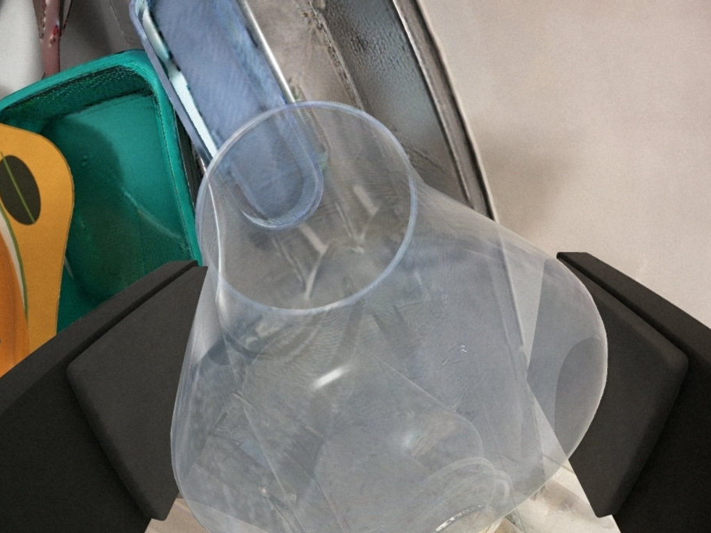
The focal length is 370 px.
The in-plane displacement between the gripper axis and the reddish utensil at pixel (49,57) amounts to 18.9 centimetres left and 11.1 centimetres up.
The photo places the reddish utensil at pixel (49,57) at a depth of 11.5 centimetres.
